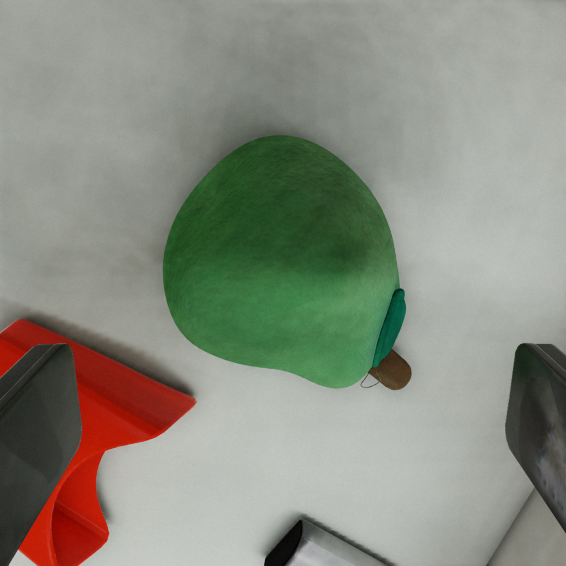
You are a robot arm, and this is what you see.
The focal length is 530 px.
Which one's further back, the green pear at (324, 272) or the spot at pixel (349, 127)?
spot at pixel (349, 127)

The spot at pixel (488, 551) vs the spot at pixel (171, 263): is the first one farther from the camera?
yes

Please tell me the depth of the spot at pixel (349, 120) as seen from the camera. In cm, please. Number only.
16.9

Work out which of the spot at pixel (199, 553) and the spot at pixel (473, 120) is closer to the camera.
spot at pixel (473, 120)

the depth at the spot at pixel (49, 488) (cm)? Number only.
8.9

